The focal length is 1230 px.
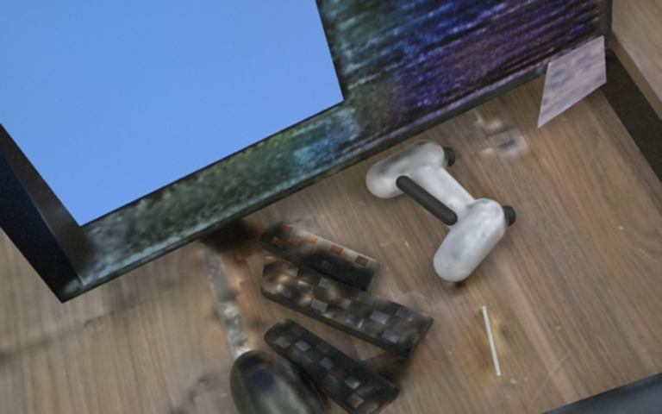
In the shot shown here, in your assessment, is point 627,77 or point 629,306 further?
point 627,77

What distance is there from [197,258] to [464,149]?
30.3 cm

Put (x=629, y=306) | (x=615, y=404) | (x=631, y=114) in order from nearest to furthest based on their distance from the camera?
(x=615, y=404), (x=629, y=306), (x=631, y=114)

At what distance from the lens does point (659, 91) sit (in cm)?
123.6

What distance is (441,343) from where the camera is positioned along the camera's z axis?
1.172 m

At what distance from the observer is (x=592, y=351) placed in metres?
1.156

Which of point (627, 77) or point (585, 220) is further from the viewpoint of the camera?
point (627, 77)

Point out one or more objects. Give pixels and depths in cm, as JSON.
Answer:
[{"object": "remote control", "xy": [377, 391], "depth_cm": 113.0}, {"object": "thin white stick", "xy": [496, 366], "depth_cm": 115.0}, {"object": "white game controller", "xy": [415, 166], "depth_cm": 124.1}]

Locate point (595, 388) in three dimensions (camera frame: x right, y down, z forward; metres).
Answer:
(0.244, 0.168, 1.135)

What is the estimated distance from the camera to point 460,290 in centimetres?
120.4

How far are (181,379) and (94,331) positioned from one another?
10.6cm

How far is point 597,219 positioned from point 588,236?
0.077 ft

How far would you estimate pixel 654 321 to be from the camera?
1.170 meters

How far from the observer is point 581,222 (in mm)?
1239

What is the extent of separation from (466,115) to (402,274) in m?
0.212

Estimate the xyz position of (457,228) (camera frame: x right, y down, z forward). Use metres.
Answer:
(0.123, 0.021, 1.196)

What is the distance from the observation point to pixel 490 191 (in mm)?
1268

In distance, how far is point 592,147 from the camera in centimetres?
129.1
